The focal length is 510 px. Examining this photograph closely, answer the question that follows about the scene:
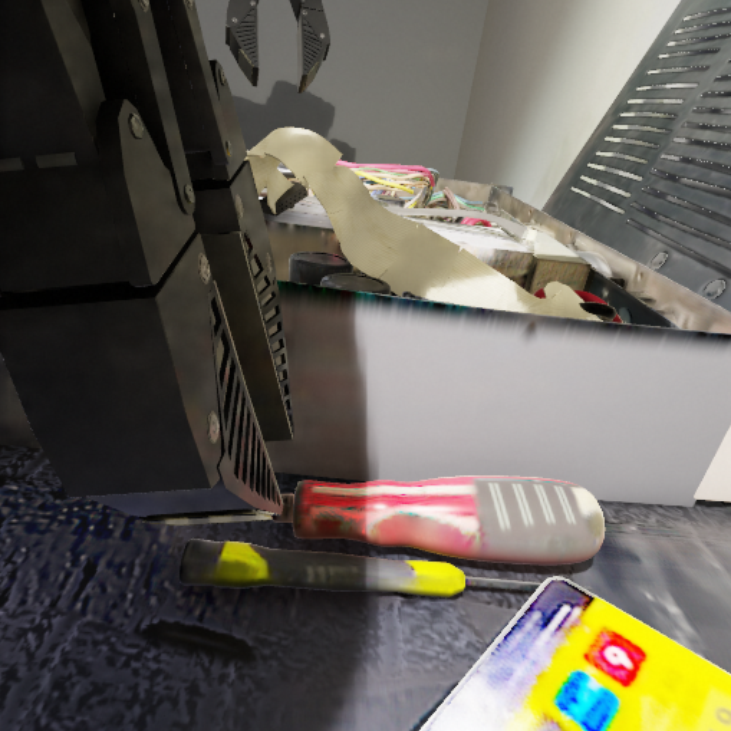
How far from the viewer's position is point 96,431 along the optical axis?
0.079 meters

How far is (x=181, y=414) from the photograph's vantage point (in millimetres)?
78

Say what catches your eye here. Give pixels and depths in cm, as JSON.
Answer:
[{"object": "dark vented cover", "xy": [638, 244], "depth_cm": 40.9}, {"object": "beige ribbon cable", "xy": [349, 211], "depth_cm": 24.9}]

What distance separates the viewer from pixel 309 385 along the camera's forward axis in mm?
205

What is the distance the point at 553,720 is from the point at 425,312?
0.128 metres

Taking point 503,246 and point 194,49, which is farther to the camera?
point 503,246

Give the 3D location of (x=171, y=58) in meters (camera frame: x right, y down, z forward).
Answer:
(-0.036, -0.057, 0.094)

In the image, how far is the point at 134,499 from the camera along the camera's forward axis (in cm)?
9.5

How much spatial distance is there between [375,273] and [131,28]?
0.515ft

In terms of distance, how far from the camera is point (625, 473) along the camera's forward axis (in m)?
0.230

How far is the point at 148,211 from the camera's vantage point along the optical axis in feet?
0.230

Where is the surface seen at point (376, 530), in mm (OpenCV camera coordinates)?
(4, 59, 181)

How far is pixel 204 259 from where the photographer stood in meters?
0.090

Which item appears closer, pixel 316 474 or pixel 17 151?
pixel 17 151

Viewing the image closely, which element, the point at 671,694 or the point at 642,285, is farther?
the point at 642,285

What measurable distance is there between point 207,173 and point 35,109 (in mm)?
51

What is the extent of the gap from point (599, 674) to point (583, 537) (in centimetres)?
6.6

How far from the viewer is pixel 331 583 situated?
0.169 metres
